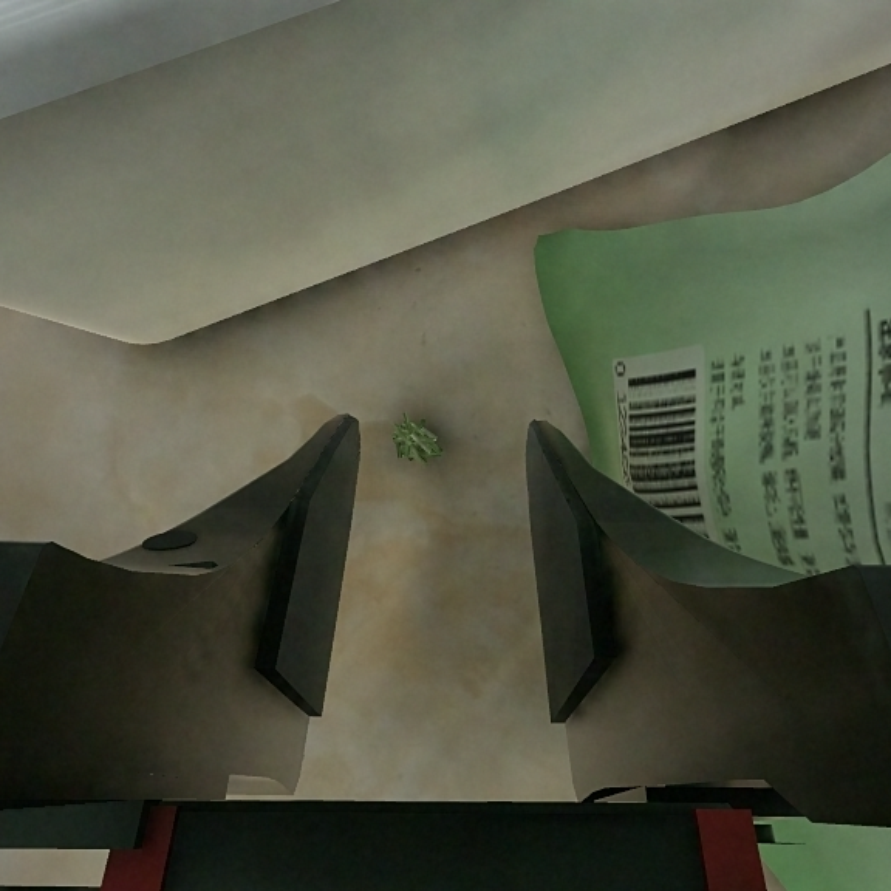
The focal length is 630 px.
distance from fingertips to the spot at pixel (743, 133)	150 mm
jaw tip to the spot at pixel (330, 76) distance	71 mm
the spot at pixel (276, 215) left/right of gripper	left
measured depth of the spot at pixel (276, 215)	133 mm
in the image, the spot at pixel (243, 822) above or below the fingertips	below
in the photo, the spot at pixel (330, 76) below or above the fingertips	above
